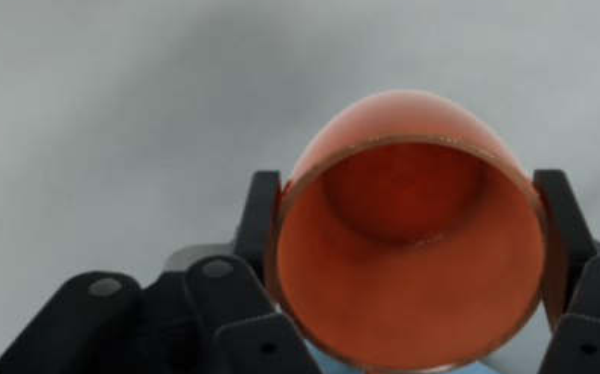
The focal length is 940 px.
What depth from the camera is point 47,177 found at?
0.347m

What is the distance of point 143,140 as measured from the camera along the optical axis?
0.337 m

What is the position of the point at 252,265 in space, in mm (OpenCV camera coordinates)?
(-9, 14, 172)

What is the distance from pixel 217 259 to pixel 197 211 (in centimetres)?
18.3

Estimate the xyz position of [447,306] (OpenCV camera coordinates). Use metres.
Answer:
(0.034, 0.028, 0.219)

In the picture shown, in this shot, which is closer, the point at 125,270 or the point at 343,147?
the point at 343,147

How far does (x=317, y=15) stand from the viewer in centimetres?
31.1

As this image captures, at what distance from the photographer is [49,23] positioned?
0.319 metres

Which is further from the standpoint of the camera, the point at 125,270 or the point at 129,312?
the point at 125,270

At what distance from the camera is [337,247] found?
0.229 m

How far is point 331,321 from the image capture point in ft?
0.693

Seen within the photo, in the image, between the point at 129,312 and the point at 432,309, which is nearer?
the point at 129,312

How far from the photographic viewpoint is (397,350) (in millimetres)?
211

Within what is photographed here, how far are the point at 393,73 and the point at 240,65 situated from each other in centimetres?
5.2

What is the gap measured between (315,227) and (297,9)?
0.110 meters

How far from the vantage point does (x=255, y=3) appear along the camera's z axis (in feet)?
1.020

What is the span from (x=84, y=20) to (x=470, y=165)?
15.4 cm

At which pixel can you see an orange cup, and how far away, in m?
[370,258], 0.233 m
